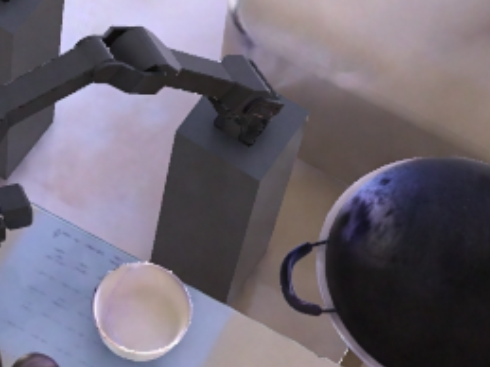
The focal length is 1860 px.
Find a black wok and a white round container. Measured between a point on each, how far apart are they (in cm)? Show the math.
Black wok: at (458, 286), depth ≈ 244.8 cm
White round container: at (152, 299), depth ≈ 242.9 cm
Difference in the image plane ≈ 40.5 cm
Depth difference = 244.8 − 242.9 = 1.9 cm
Straight-line distance = √(difference in the image plane² + depth difference²) = √(40.5² + 1.9²) = 40.5 cm
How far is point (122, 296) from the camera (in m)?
2.428
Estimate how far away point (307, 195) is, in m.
3.086
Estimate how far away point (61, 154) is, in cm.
310.8
